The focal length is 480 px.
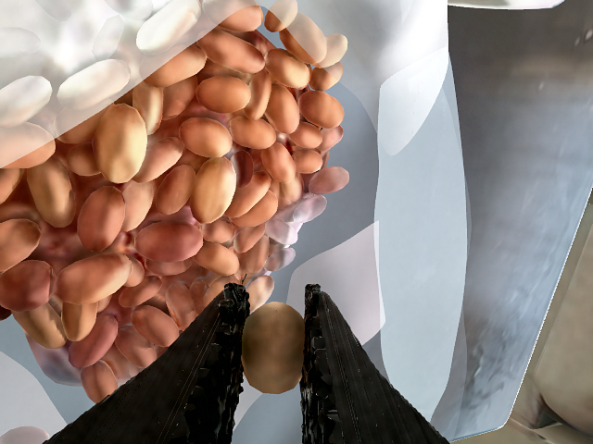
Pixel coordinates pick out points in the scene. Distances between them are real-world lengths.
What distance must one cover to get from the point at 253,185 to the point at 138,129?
4.1 centimetres

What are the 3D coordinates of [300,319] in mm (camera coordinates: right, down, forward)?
(1, 20, 100)

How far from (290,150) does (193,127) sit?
0.145ft

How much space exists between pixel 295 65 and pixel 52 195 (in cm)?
7.2

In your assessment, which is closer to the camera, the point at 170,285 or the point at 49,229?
the point at 49,229

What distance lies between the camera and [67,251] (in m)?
0.13

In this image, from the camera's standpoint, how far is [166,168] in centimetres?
12.7

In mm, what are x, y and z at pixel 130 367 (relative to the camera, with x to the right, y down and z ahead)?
(-53, 46, 153)

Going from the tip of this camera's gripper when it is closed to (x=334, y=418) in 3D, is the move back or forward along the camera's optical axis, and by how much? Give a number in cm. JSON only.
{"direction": "back", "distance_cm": 4.8}

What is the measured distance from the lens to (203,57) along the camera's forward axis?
0.12 meters

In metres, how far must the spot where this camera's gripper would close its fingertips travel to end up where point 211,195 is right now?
0.04

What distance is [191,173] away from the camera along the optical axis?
0.13 metres

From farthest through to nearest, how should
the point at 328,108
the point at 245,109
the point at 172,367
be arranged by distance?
the point at 328,108 > the point at 245,109 > the point at 172,367

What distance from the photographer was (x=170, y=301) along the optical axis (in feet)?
0.50

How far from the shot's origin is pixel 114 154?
0.11 metres

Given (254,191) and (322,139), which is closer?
(254,191)

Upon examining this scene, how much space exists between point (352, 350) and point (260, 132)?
80mm

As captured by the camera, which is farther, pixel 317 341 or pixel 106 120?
pixel 106 120

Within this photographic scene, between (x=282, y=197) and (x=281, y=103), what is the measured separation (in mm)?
38

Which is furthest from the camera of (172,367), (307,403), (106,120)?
(106,120)

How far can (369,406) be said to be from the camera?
0.198ft

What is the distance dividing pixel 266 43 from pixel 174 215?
0.186ft

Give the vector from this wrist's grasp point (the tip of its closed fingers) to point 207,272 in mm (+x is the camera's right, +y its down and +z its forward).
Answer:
(-25, -2, 54)

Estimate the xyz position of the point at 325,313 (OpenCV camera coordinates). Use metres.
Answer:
(0.005, 0.017, 0.089)

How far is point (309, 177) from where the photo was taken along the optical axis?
6.81 inches

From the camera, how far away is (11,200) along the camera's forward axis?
0.11m
